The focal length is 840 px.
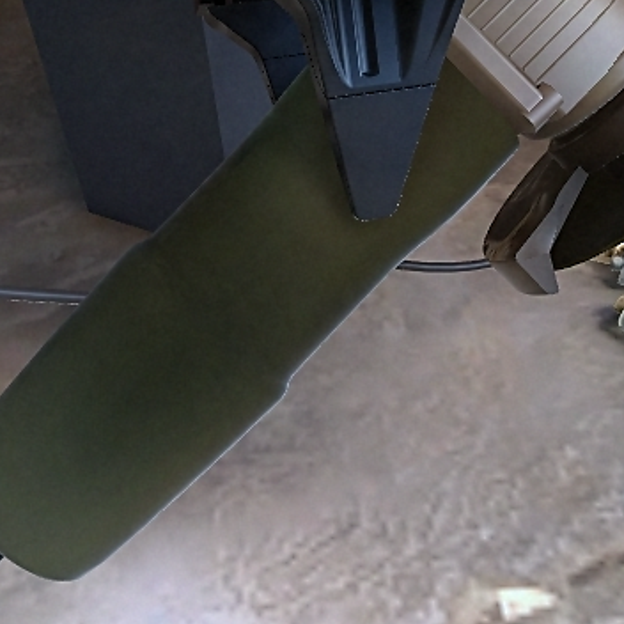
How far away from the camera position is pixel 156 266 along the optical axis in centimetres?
22.9

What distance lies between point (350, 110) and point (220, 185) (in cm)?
4.6

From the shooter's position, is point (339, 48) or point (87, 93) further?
point (87, 93)

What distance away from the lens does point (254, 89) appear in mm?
538

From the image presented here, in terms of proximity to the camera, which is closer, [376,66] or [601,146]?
[376,66]

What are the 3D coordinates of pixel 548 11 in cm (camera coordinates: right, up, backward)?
(6.5, 8.3, -23.0)

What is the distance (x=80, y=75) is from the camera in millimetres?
544

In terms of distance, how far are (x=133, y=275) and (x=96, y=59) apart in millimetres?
346

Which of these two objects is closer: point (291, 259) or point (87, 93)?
point (291, 259)

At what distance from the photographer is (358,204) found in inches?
8.66

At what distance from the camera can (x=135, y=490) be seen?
232 millimetres

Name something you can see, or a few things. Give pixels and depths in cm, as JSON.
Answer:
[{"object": "angle grinder", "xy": [592, 87], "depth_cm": 23.5}]

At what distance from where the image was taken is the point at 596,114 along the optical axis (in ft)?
0.798

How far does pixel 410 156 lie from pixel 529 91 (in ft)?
0.130

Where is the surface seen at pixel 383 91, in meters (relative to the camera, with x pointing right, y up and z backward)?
(0.018, 0.055, -0.207)

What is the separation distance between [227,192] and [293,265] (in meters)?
0.028

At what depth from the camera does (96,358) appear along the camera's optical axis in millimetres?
226

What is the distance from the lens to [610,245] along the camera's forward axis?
23.1cm
